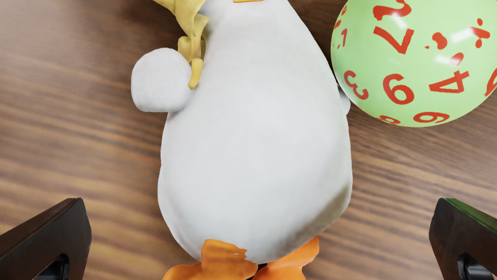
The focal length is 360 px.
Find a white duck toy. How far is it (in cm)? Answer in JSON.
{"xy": [239, 169], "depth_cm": 9.3}
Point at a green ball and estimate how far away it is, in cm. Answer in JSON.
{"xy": [386, 53], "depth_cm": 12.3}
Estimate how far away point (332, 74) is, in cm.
13.8
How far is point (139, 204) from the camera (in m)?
0.164
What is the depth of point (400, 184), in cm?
16.6
